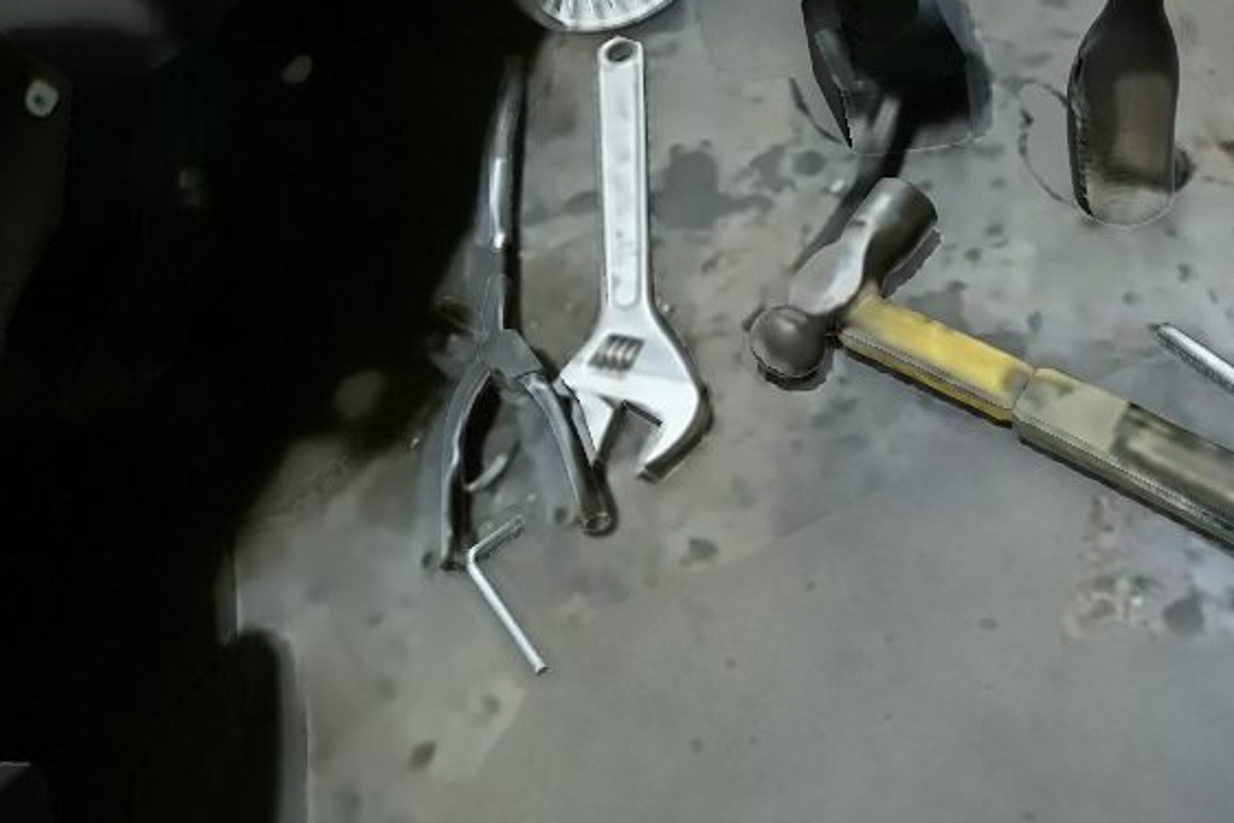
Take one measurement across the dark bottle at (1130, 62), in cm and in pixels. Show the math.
True span ≈ 4.9 cm
Endpoints: (1073, 61), (1178, 63)
Span in the image = √((1178 - 1073)² + (63 - 61)²) = 105 px
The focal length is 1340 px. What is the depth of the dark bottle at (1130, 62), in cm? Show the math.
Distance = focal length · true span / span in the image = 1340 · 4.9 / 105 = 62.5 cm
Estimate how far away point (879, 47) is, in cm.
76.0
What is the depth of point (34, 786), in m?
0.101
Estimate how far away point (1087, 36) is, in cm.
66.1
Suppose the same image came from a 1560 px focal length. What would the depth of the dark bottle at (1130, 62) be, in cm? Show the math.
Distance = focal length · true span / span in the image = 1560 · 4.9 / 105 = 72.8 cm
